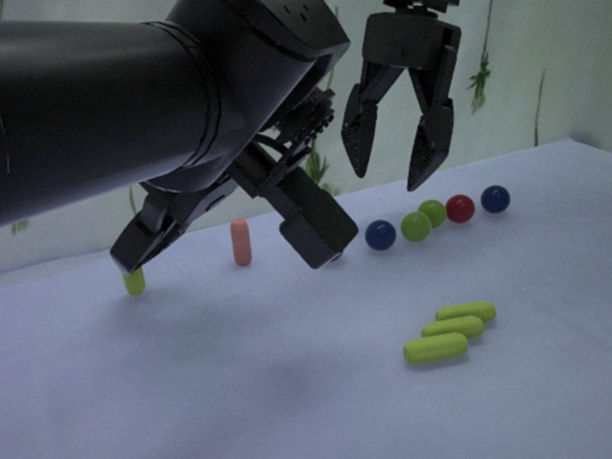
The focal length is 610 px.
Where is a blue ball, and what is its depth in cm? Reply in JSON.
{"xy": [385, 235], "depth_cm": 64.9}
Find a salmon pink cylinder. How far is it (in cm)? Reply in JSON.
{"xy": [237, 228], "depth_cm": 63.2}
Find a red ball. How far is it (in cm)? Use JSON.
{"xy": [459, 206], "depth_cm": 69.7}
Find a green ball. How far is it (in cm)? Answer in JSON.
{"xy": [410, 226], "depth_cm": 66.4}
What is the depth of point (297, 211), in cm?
44.7
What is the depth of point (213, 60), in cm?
30.1
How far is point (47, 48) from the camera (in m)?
0.218
